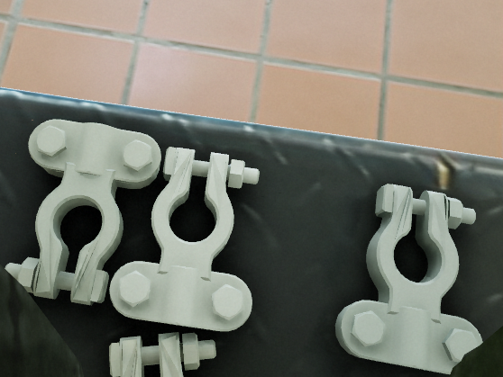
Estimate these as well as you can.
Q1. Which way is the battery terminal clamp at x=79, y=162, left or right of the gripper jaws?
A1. left

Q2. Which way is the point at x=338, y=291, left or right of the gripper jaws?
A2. right

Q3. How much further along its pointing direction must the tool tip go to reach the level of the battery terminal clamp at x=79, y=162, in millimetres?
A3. approx. 140 millimetres

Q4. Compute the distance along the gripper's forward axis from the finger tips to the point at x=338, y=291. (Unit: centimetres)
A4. approx. 13.6 centimetres

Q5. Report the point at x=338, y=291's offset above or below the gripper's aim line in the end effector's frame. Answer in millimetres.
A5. down: 60 millimetres

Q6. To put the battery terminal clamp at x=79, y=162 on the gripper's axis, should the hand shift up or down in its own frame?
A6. down

